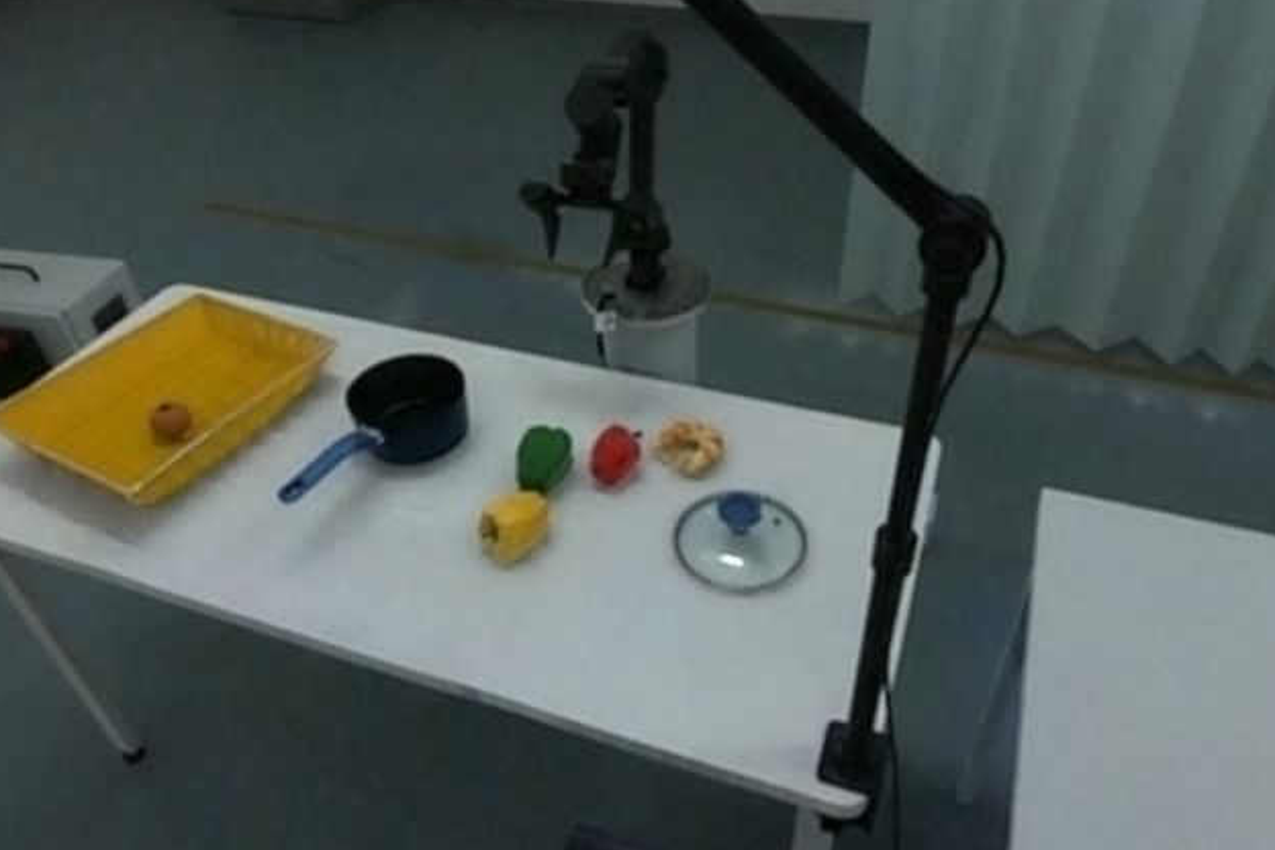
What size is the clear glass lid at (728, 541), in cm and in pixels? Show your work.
True size ≈ 17.2 cm
Edge pixels: (672, 541), (807, 541)
Apparent size = 807 - 672 = 135 px
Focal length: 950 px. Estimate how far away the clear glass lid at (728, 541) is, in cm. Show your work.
Depth = focal length · true size / apparent size = 950 · 17.2 / 135 = 121.0 cm
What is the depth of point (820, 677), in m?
1.07
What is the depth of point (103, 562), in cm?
124.3
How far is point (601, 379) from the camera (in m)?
1.51
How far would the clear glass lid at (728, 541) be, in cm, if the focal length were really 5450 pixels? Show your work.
Depth = focal length · true size / apparent size = 5450 · 17.2 / 135 = 694.4 cm
